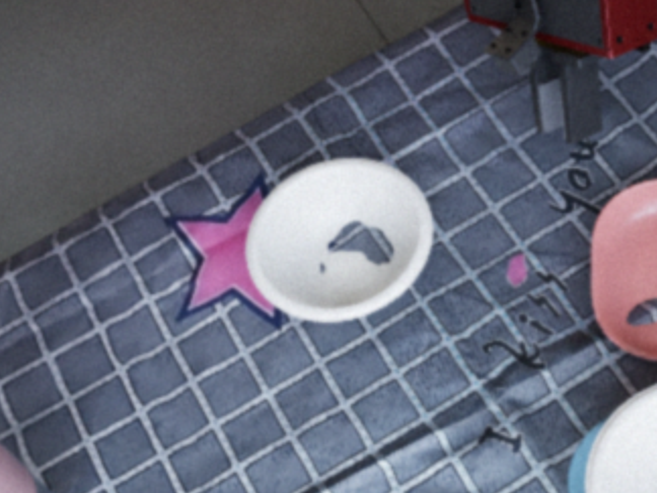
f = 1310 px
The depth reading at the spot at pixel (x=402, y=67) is 1063 millimeters.
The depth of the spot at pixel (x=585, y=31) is 833 millimeters.
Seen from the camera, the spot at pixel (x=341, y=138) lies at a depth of 1037 millimeters.
